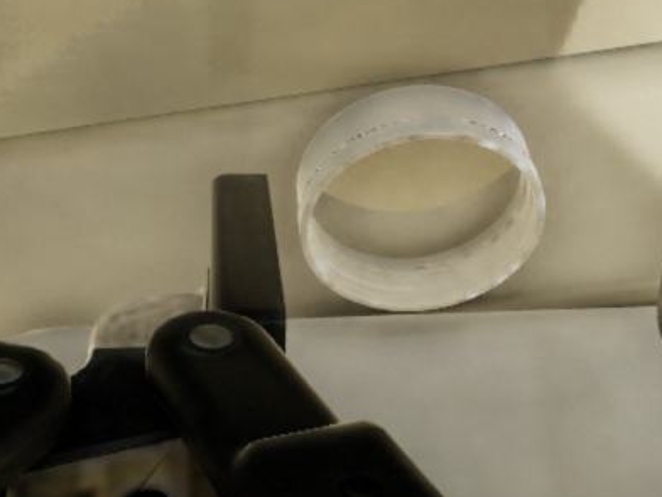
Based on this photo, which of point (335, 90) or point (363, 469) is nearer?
point (363, 469)

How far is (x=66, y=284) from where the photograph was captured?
200mm

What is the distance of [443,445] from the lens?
0.19 metres

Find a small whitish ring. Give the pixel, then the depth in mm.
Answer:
(451, 151), 189 mm

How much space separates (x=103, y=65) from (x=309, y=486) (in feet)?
0.32

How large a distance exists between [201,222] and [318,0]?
0.130 ft

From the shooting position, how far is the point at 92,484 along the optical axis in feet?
0.37

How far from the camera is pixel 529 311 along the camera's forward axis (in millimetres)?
212

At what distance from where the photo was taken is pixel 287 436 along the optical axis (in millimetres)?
99

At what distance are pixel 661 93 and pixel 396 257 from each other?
45 mm

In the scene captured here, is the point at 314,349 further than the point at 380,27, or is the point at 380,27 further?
the point at 314,349

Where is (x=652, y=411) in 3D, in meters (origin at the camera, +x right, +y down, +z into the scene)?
(0.046, 0.023, 0.198)

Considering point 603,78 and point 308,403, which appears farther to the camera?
point 603,78

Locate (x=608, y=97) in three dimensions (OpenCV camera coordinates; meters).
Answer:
(0.038, -0.021, 0.185)

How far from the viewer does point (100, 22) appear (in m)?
0.17

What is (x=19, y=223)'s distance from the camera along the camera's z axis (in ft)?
0.63

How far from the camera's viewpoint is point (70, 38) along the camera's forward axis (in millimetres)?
172

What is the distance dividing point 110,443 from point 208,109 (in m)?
0.08
